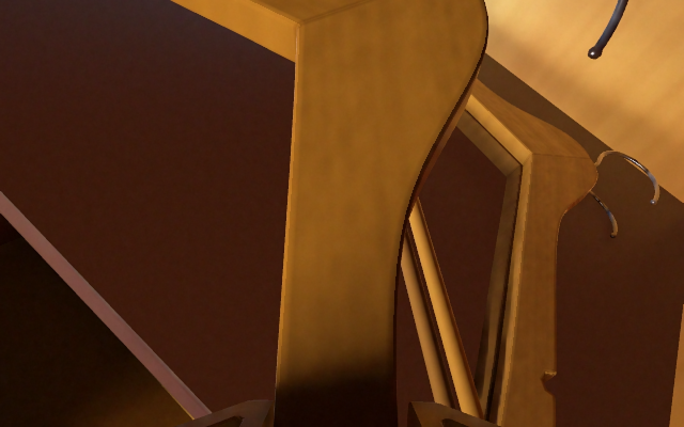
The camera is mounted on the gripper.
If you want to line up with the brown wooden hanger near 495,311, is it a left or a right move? Right
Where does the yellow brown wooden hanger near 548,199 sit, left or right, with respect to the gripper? Right
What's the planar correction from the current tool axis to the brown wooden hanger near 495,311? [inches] Right 3.2 in and down 3.2 in
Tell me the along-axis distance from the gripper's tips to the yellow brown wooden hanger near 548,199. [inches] About 8.9 in
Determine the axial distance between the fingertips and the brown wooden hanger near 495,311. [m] About 0.152 m
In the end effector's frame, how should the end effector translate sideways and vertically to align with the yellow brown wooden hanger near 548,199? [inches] Right 5.2 in and down 1.8 in
